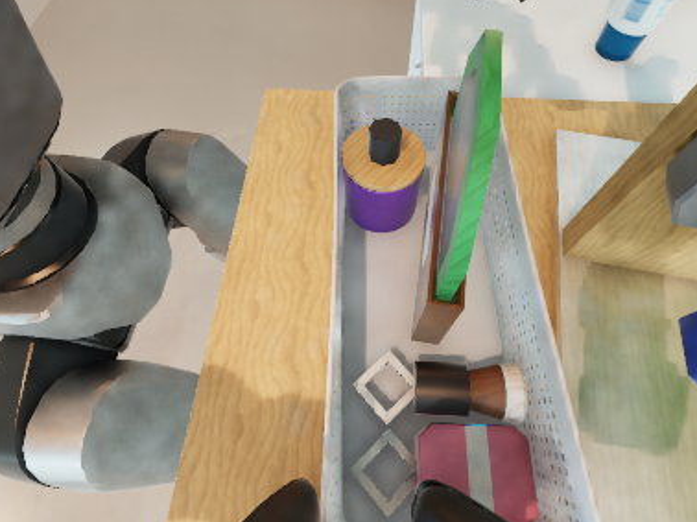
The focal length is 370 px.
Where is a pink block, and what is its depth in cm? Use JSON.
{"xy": [506, 476], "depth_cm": 16.6}
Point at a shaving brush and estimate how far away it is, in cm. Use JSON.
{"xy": [437, 397], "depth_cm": 17.5}
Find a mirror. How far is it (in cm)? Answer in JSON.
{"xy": [485, 122], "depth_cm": 11.9}
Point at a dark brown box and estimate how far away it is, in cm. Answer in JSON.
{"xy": [430, 310], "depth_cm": 16.2}
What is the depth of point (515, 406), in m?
0.173
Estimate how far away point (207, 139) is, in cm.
36.8
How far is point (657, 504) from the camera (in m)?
0.176
